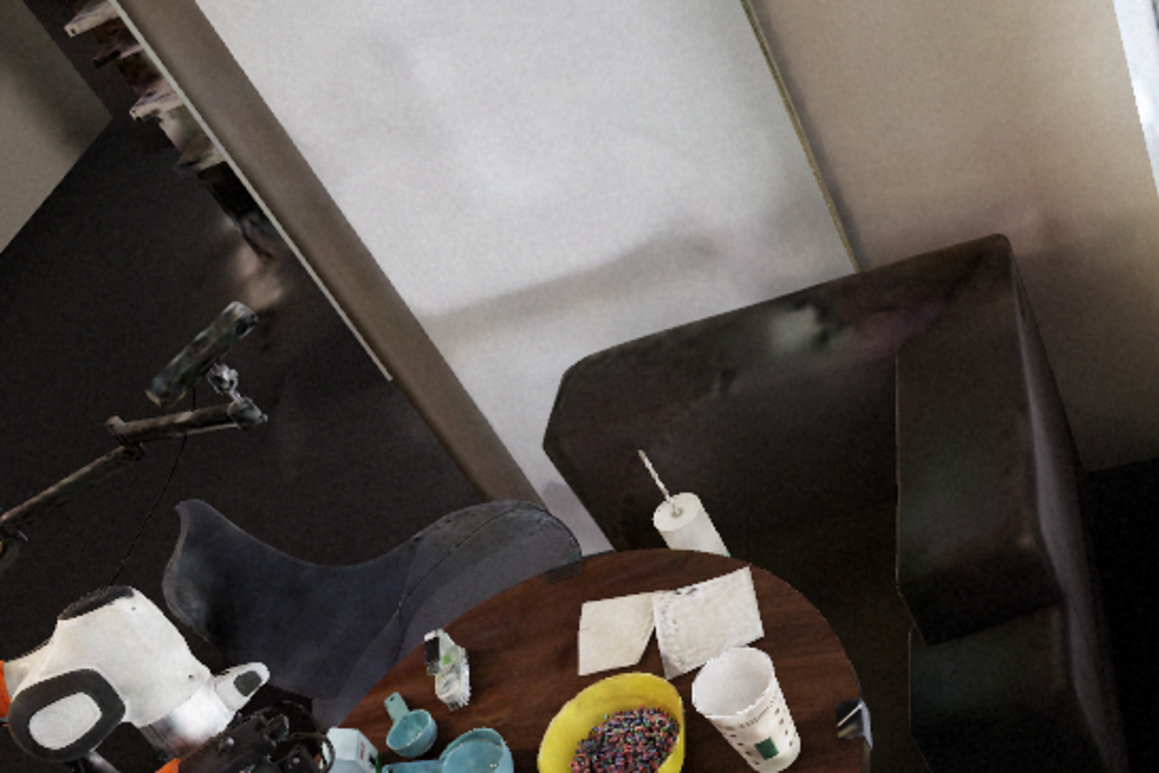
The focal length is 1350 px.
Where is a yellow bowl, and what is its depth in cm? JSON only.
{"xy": [574, 727], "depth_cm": 153.2}
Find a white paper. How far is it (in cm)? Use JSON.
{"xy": [601, 633], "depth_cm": 168.9}
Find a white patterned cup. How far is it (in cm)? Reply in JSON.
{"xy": [733, 708], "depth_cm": 143.4}
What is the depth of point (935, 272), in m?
2.507
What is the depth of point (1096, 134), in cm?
245.2
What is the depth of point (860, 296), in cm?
255.3
